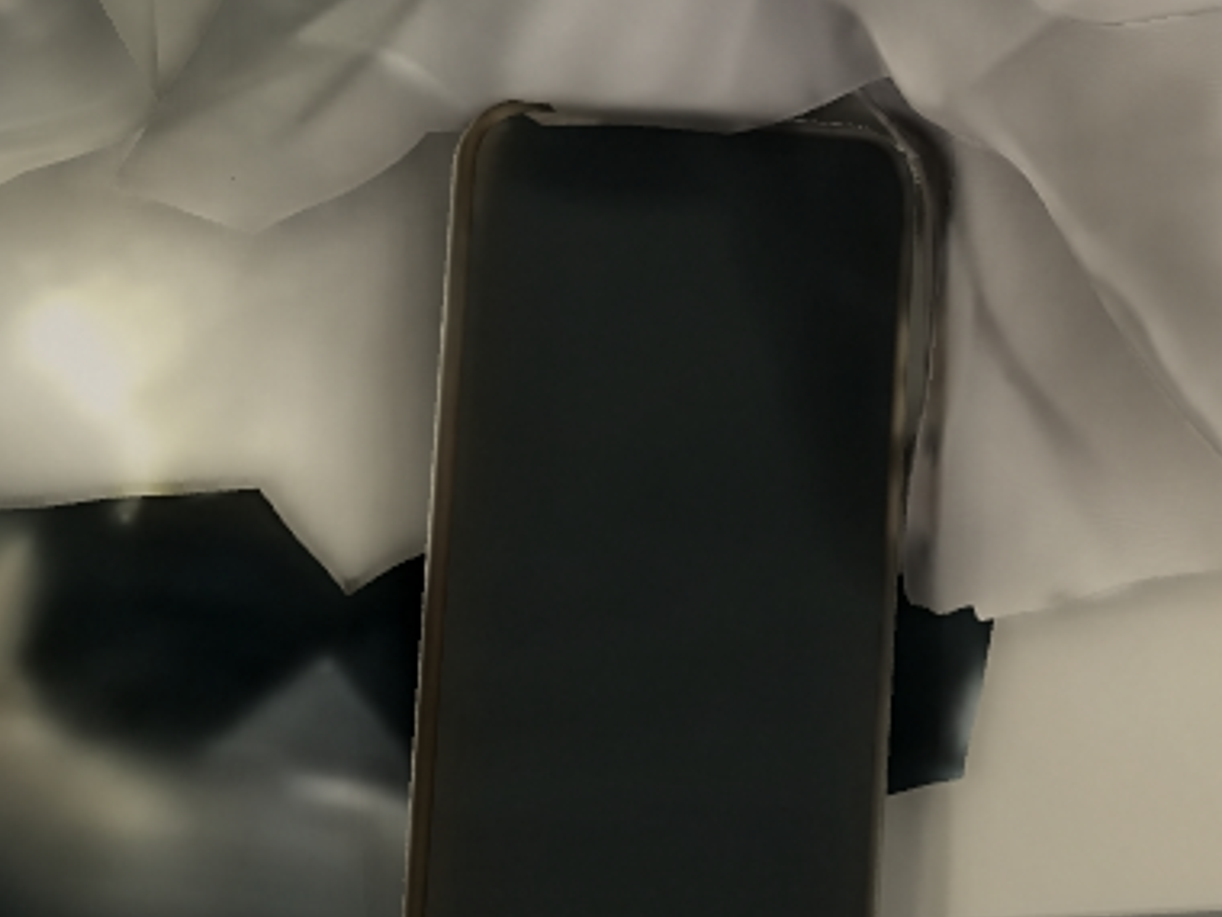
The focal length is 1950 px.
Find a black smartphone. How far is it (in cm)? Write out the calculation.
Pixel: (599, 416)
Endpoints: (422, 617), (893, 645)
Size in the image = √((893 − 422)² + (645 − 617)²) = 472 px
Physical size ≈ 7.3 cm
Distance from the camera = focal length × physical size / size in the image = 1950 × 7.3 / 472 = 30.2 cm
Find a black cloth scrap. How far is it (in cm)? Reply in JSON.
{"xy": [197, 651], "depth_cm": 30.7}
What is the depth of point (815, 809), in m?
0.296
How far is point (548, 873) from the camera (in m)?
0.292
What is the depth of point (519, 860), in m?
0.291
